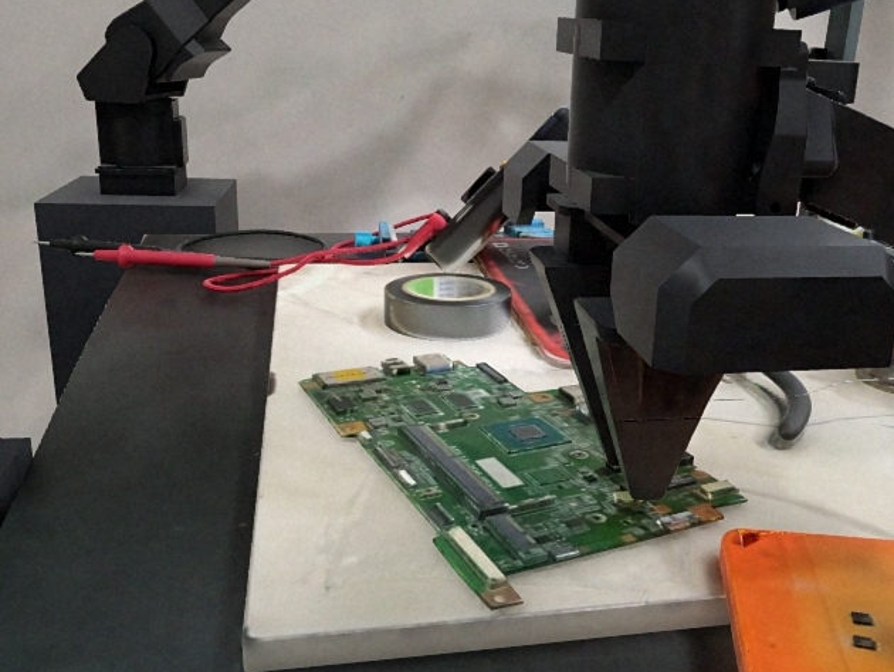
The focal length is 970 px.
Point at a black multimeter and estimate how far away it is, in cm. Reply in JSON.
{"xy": [459, 232], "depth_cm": 60.5}
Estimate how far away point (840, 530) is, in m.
0.327
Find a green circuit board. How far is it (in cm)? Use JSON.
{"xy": [530, 475], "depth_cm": 34.8}
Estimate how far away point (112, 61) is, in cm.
79.0
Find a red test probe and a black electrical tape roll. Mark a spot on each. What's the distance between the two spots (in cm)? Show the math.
Red test probe: at (131, 257), depth ≈ 63.6 cm
Black electrical tape roll: at (440, 310), depth ≈ 49.0 cm
Gap in the image plane ≈ 22.1 cm
Depth gap = 63.6 - 49.0 = 14.6 cm
Total distance = √(gap in the image plane² + depth gap²) = √(22.1² + 14.6²) = 26.5 cm
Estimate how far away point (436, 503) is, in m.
0.323
